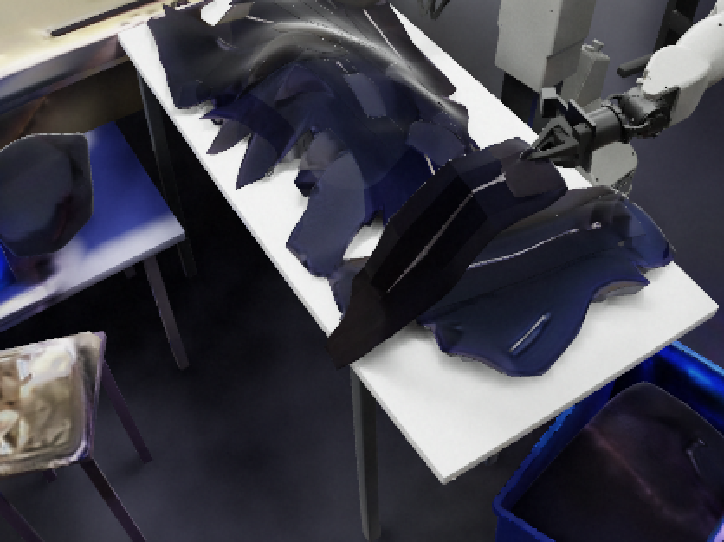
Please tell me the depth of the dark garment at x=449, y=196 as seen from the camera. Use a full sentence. The distance from the camera to the dark garment at x=449, y=196 is 4.0ft.
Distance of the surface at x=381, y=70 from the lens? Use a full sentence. In this image, the depth of the surface at x=381, y=70 is roughly 5.7ft.
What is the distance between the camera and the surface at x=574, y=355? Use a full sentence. The photo places the surface at x=574, y=355 at a depth of 4.5ft.
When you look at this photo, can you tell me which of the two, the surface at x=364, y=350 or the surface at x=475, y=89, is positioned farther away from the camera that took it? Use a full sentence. Between the surface at x=364, y=350 and the surface at x=475, y=89, the more distant from the lens is the surface at x=475, y=89.
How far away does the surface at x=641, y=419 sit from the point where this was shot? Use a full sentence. The surface at x=641, y=419 has a depth from the camera of 6.3ft.
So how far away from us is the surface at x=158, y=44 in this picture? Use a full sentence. The surface at x=158, y=44 lies at roughly 6.3ft from the camera.
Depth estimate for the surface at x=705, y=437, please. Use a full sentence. The surface at x=705, y=437 has a depth from the camera of 6.4ft.
